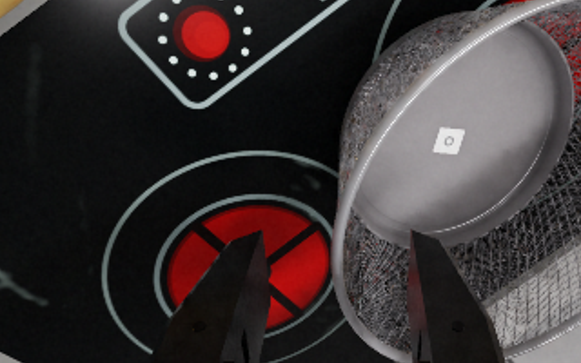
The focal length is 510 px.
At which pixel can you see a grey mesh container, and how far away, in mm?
(474, 138), 184 mm

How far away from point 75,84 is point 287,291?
0.340ft

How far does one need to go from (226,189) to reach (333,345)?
9.3 centimetres

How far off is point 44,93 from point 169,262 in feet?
0.218

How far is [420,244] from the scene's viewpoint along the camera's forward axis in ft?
0.405

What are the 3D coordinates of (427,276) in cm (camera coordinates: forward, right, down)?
(11.1, 3.1, 2.2)

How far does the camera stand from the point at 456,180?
7.53 inches

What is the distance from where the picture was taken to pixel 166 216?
0.578 feet

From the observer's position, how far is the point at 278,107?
166 mm

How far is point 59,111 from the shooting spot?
0.506 ft

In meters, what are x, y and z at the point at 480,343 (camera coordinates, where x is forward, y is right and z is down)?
(0.092, 0.036, 0.031)

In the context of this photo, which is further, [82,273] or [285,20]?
[82,273]

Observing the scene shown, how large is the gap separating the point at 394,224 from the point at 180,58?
98 mm

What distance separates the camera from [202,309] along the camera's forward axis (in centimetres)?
10.8

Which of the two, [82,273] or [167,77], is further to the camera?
[82,273]

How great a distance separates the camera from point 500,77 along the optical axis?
0.174 meters

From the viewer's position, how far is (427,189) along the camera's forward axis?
190 millimetres

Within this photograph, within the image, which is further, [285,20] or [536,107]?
[536,107]
